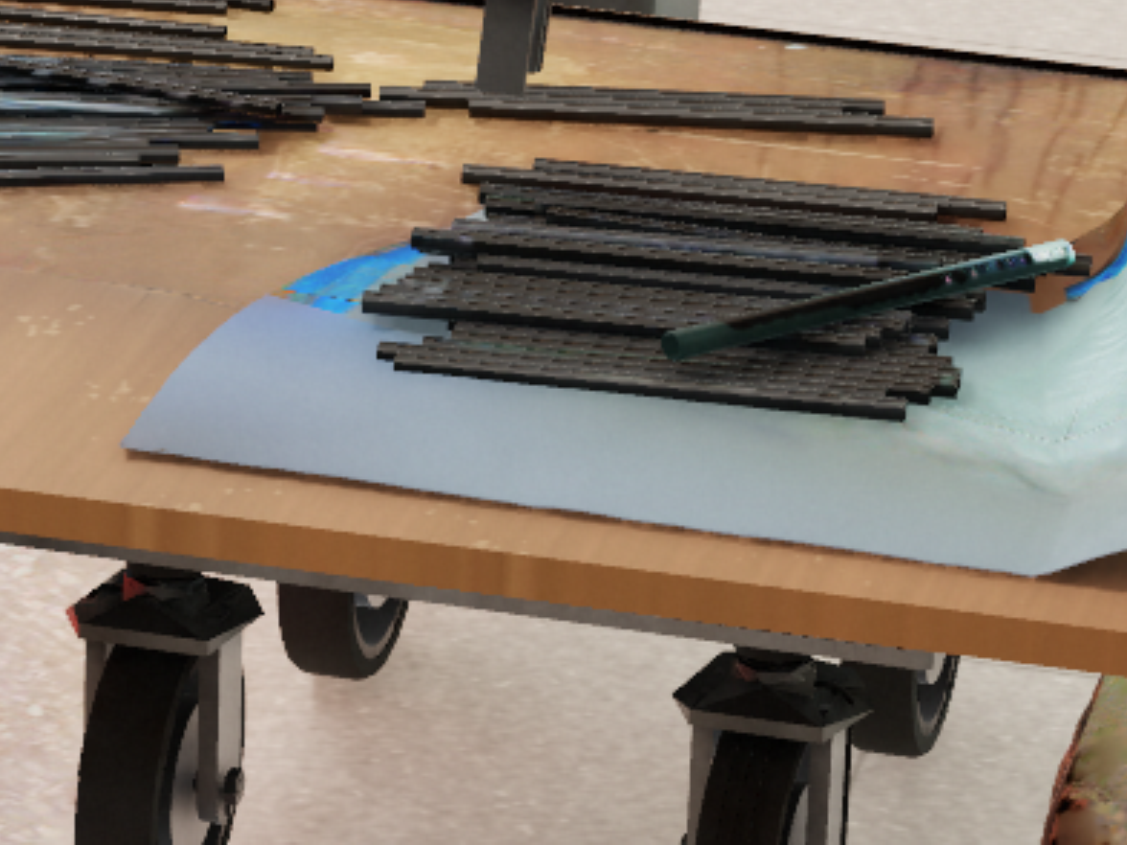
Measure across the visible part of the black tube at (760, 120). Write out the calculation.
Real size ≈ 22.8 cm
Edges: (468, 107), (934, 128)
Apparent size = sqrt((934 - 468)^2 + (128 - 107)^2) = 466 px
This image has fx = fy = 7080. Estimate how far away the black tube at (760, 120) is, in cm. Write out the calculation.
Depth = focal length * real size / apparent size = 7080 * 22.8 / 466 = 346.4 cm
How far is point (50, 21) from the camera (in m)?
3.571
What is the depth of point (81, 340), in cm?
316.7
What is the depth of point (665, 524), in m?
2.986
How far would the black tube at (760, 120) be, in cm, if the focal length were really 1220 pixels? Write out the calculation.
Depth = focal length * real size / apparent size = 1220 * 22.8 / 466 = 59.7 cm
